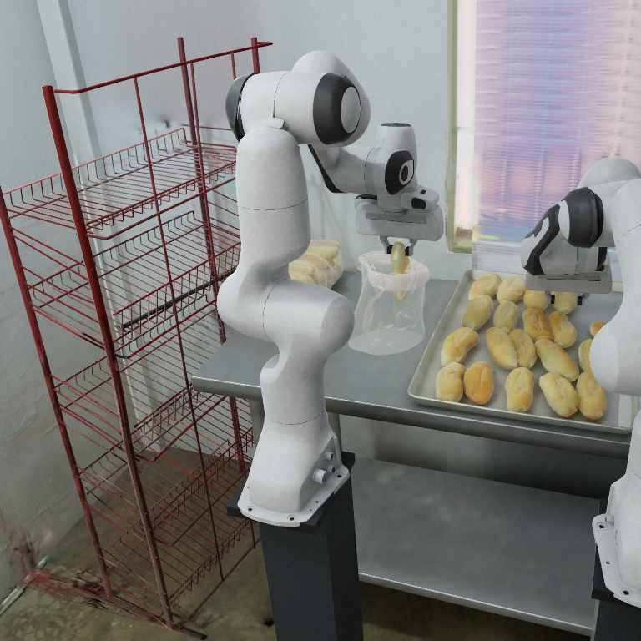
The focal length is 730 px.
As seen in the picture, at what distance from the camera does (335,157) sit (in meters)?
1.470

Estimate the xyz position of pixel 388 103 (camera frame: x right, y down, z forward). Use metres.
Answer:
(0.187, -0.599, 2.007)

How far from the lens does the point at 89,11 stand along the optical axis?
2.211 metres

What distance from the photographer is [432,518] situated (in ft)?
7.064

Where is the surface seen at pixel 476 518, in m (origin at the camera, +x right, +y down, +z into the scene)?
(0.459, 0.582, 2.139)

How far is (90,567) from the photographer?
2.443 meters

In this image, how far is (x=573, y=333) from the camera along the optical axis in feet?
5.582

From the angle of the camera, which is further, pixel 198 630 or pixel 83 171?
pixel 83 171

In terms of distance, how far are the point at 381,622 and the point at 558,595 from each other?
0.547 m

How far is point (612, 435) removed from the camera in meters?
1.406

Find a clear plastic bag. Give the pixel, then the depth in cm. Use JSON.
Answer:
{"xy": [399, 319], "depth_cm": 169.7}

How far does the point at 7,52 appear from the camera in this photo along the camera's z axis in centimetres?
212.5

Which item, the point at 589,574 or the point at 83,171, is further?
the point at 83,171

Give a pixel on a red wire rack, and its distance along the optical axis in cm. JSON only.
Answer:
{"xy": [71, 195], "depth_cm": 153.1}

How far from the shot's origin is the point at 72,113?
7.723 ft

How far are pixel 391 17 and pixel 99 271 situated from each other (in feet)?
4.465

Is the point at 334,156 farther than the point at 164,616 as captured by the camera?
No

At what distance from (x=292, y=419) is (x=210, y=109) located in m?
1.290

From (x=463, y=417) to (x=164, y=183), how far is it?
138.2cm
